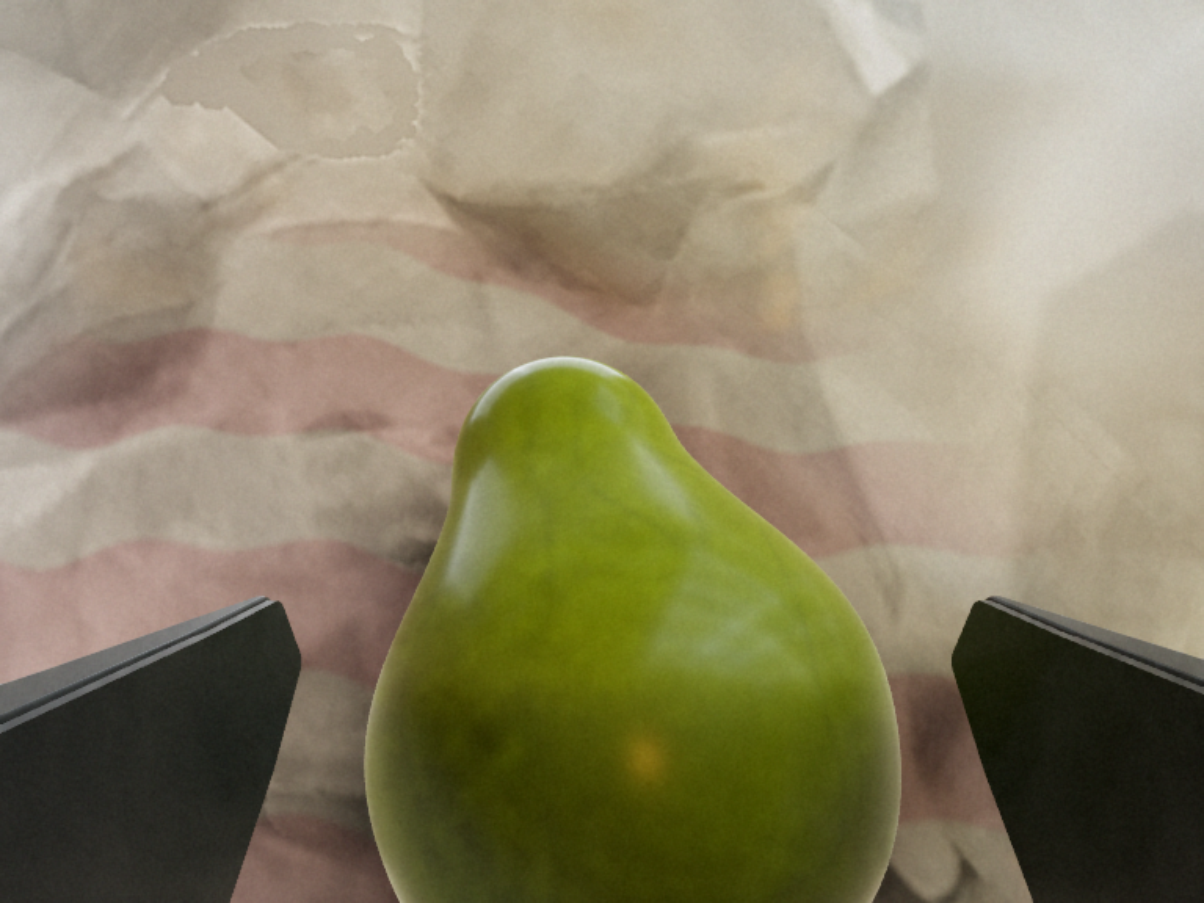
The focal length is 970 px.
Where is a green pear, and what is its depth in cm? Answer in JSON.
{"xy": [525, 687], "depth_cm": 9.9}
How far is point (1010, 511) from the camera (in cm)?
15.4
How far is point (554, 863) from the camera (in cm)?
9.4
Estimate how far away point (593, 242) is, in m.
0.174
